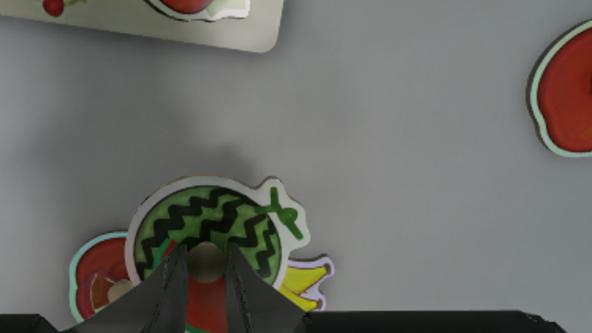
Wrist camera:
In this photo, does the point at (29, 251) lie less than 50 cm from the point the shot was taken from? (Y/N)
Y
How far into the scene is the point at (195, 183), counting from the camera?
Roughly 14.6 cm
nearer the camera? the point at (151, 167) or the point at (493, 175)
The point at (151, 167)
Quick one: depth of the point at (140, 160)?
Roughly 20.8 cm
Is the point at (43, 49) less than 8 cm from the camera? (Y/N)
N
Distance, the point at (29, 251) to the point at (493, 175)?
Roughly 22.7 cm
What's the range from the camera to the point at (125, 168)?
Roughly 20.8 cm
